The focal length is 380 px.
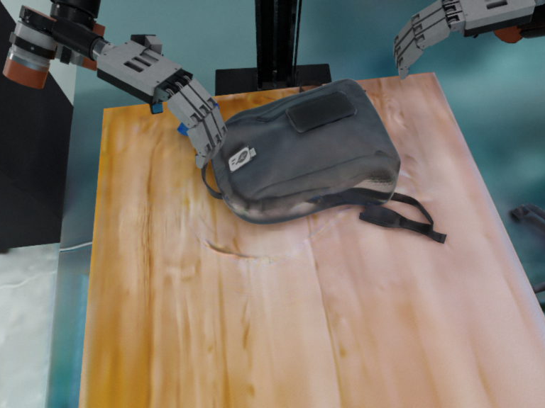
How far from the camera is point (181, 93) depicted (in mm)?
658

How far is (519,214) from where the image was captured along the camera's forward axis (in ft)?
5.804

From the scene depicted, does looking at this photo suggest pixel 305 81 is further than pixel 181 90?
Yes

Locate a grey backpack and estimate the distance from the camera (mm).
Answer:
(252, 186), 888 mm

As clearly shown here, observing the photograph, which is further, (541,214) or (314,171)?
(541,214)

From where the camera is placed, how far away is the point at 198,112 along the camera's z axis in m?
0.673

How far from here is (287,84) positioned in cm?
157.2

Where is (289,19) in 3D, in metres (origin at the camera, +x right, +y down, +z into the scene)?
(0.058, -0.655, 1.336)

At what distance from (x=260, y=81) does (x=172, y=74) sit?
926 millimetres

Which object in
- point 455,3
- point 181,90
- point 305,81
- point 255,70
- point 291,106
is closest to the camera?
point 181,90

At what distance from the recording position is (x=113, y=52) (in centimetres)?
65.0

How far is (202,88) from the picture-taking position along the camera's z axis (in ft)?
2.300

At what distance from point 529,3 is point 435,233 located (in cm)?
49.7

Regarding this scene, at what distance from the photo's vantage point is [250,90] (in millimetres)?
1648

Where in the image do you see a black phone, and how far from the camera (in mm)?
(341, 108), 906 mm

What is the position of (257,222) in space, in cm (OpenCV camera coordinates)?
(-3.7, 4.5, 90.8)

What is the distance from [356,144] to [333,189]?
116 millimetres

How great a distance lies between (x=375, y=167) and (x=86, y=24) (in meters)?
0.768

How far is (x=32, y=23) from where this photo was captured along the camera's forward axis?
65.0 cm
